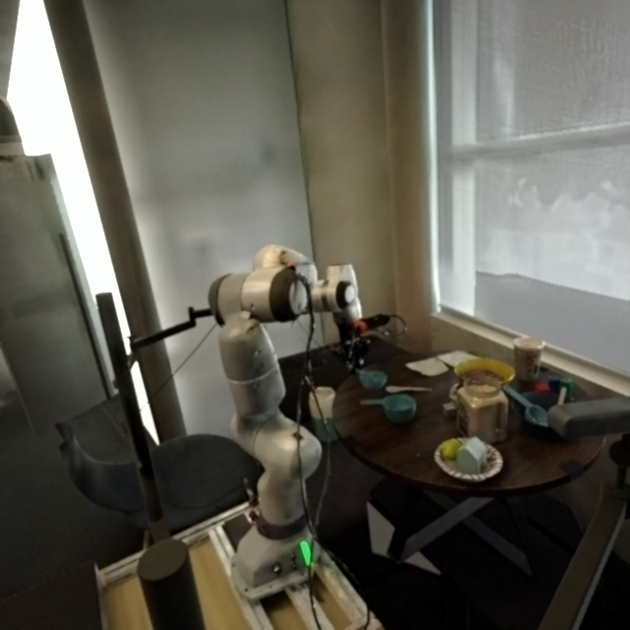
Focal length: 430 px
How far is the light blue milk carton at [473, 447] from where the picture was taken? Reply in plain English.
From where the picture was taken, the light blue milk carton at [473, 447] is about 1.00 m away.
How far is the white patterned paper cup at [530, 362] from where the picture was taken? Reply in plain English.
From where the picture was taken, the white patterned paper cup at [530, 362] is about 1.36 m away.
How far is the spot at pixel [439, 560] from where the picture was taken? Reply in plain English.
From where the picture was taken, the spot at pixel [439, 560] is about 1.29 m away.
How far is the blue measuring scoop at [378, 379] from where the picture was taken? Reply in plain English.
From where the picture was taken, the blue measuring scoop at [378, 379] is about 1.36 m away.
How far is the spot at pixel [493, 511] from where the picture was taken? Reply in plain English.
From where the picture was taken, the spot at pixel [493, 511] is about 1.45 m away.
